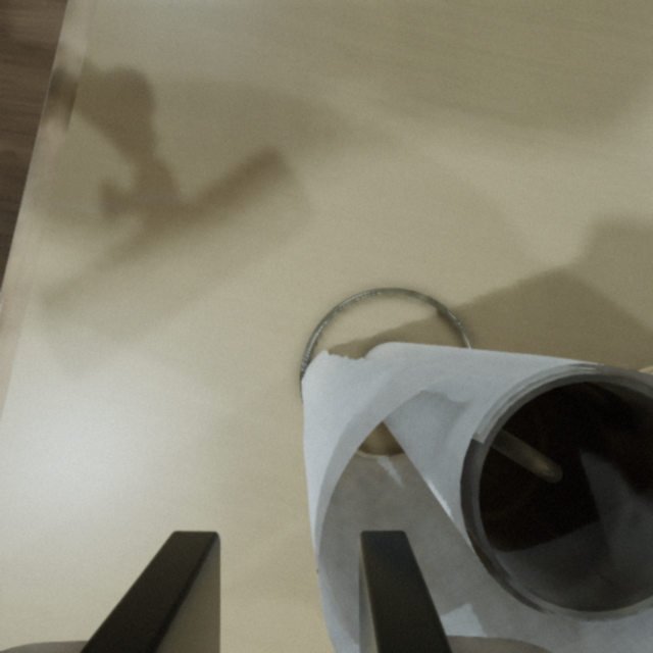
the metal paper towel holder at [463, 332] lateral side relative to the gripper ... right
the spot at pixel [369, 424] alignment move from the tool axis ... 1.4 cm to the right / 2.3 cm up
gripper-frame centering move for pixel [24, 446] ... 20.8 cm to the left / 3.5 cm down
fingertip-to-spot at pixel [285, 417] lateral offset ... 2.4 cm to the left
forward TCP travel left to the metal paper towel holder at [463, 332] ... 29.4 cm
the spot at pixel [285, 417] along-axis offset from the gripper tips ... 29.9 cm
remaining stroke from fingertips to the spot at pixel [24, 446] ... 29.9 cm
